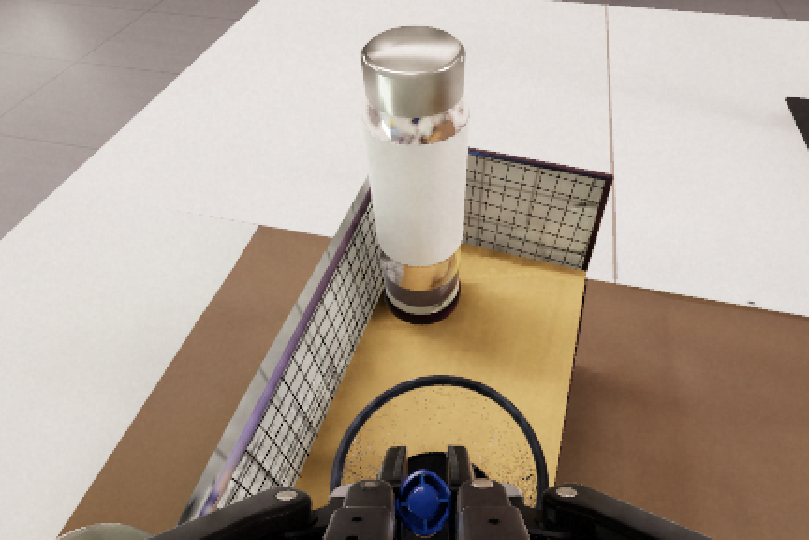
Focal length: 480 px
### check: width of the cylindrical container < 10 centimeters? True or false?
true

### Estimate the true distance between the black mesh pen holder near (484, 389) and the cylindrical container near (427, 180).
Just about 11.0 centimeters.

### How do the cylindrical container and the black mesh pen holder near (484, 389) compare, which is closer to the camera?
The black mesh pen holder is closer.

